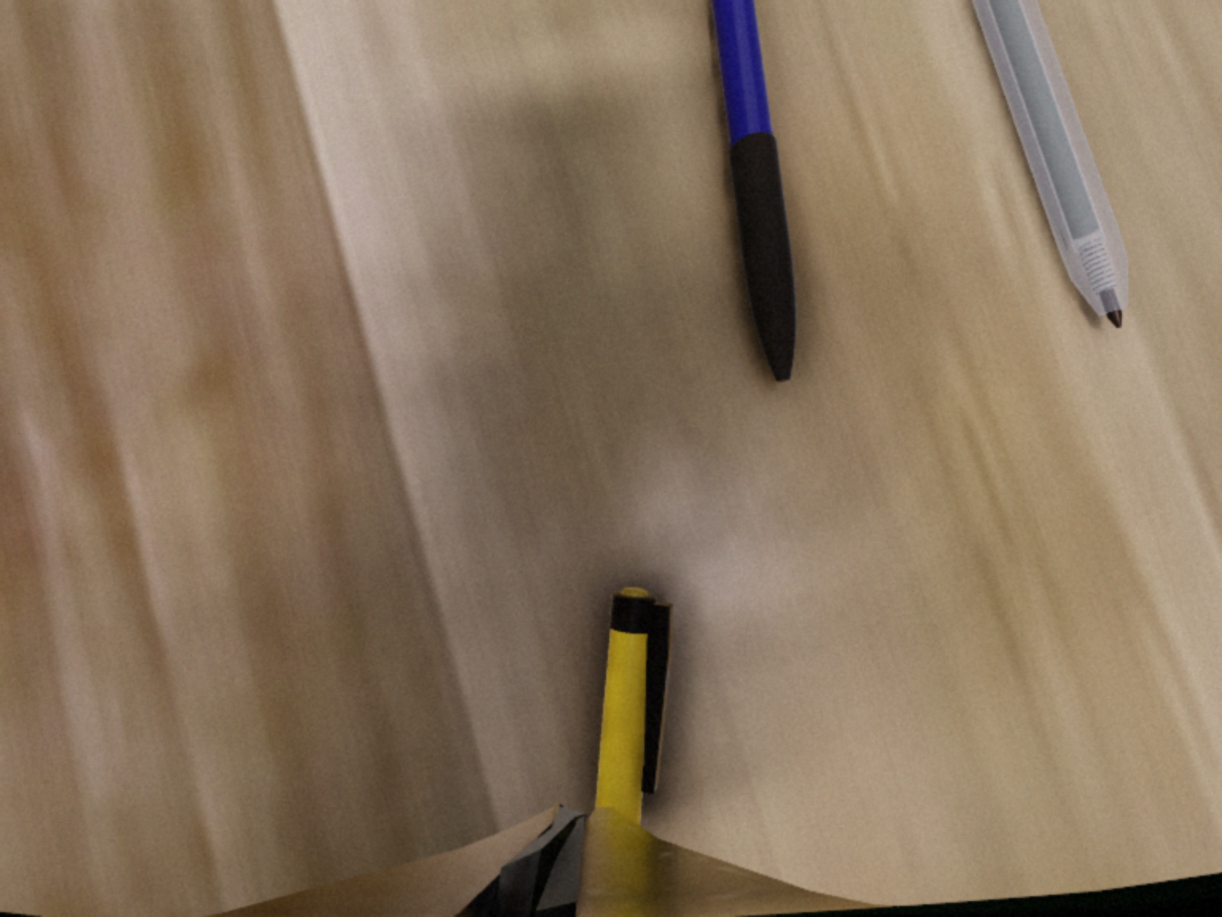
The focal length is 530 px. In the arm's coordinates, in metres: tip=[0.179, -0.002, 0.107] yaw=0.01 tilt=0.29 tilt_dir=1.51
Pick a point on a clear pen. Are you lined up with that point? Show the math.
Clear pen: pixel (1052, 166)
Where the gripper would land: (587, 695)
Error right in the picture ≈ 0.107 m
Error up in the picture ≈ 0.120 m
Picture right, in the arm's axes = (cos(yaw), sin(yaw)) = (cos(0.01), sin(0.01)) = (1.000, 0.010)
Picture up, in the arm's axes = (-sin(yaw), cos(yaw)) = (-0.010, 1.000)
Move = error right × picture right + error up × picture up = 0.107 × (1.000, 0.010) + 0.120 × (-0.010, 1.000) = (0.106, 0.121) m
Target = tip + move = (0.179, -0.002) + (0.106, 0.121) = (0.285, 0.119) m
Distance to move = √(0.106² + 0.121²) = 0.161 m
Lined up (within 0.02 m)? 0.161 ≥ 0.02, so no
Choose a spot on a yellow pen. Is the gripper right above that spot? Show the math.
Yellow pen: pixel (632, 631)
Where the gripper would land: (587, 695)
Error right in the picture ≈ 0.010 m
Error up in the picture ≈ 0.017 m
Picture right, in the arm's axes = (cos(yaw), sin(yaw)) = (cos(0.01), sin(0.01)) = (1.000, 0.010)
Picture up, in the arm's axes = (-sin(yaw), cos(yaw)) = (-0.010, 1.000)
Move = error right × picture right + error up × picture up = 0.010 × (1.000, 0.010) + 0.017 × (-0.010, 1.000) = (0.010, 0.017) m
Target = tip + move = (0.179, -0.002) + (0.010, 0.017) = (0.189, 0.015) m
Distance to move = √(0.010² + 0.017²) = 0.01972 m
Lined up (within 0.02 m)? 0.01972 < 0.02, so yes
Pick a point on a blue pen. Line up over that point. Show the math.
Blue pen: pixel (761, 182)
Where the gripper would land: (587, 695)
Error right in the picture ≈ 0.039 m
Error up in the picture ≈ 0.114 m
Picture right, in the arm's axes = (cos(yaw), sin(yaw)) = (cos(0.01), sin(0.01)) = (1.000, 0.010)
Picture up, in the arm's axes = (-sin(yaw), cos(yaw)) = (-0.010, 1.000)
Move = error right × picture right + error up × picture up = 0.039 × (1.000, 0.010) + 0.114 × (-0.010, 1.000) = (0.038, 0.114) m
Target = tip + move = (0.179, -0.002) + (0.038, 0.114) = (0.217, 0.112) m
Distance to move = √(0.038² + 0.114²) = 0.120 m
Already lined up (within 0.02 m)? 0.120 ≥ 0.02, so no
